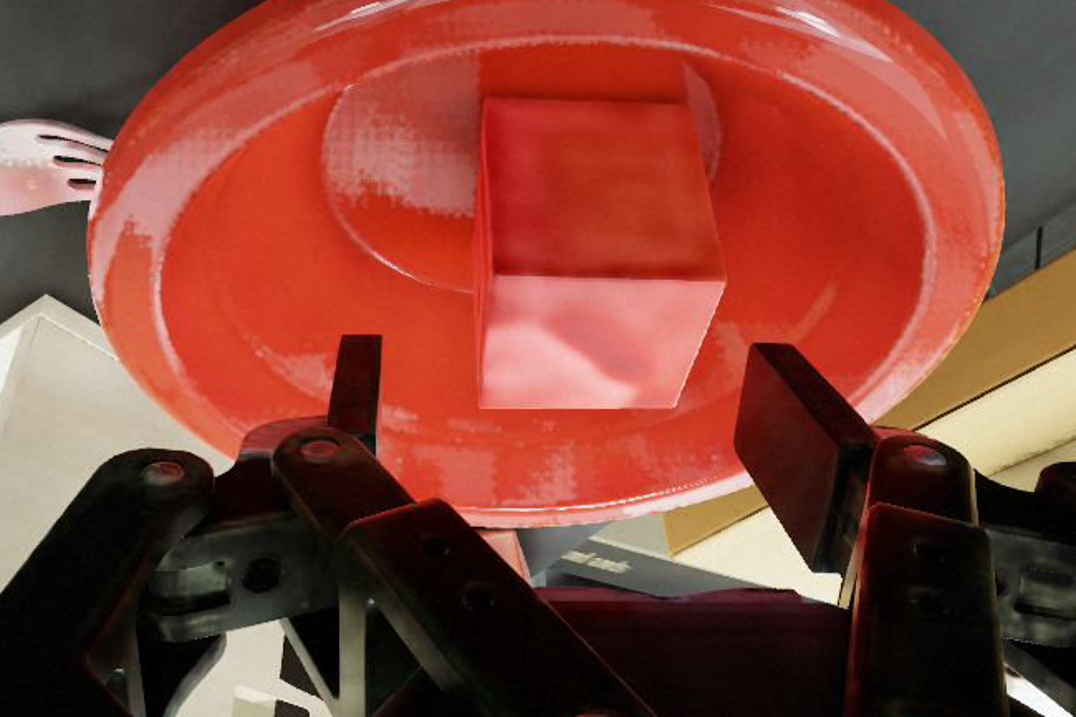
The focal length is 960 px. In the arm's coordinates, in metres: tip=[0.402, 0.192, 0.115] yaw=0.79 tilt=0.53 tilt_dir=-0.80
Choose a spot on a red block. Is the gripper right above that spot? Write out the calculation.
Red block: pixel (628, 224)
Spot straight below the gripper: (550, 287)
Gap right in the picture ≈ 0.016 m
Gap up in the picture ≈ 0.004 m
Picture right, in the arm's axes = (cos(yaw), sin(yaw)) = (cos(0.79), sin(0.79)) = (0.704, 0.710)
Picture up, in the arm's axes = (-sin(yaw), cos(yaw)) = (-0.710, 0.704)
Move = gap right × picture right + gap up × picture up = 0.016 × (0.704, 0.710) + 0.004 × (-0.710, 0.704) = (0.008, 0.014) m
Target = tip + move = (0.402, 0.192) + (0.008, 0.014) = (0.410, 0.206) m
Distance to move = √(0.008² + 0.014²) = 0.016 m
Lined up (within 0.02 m)? 0.016 < 0.02, so yes
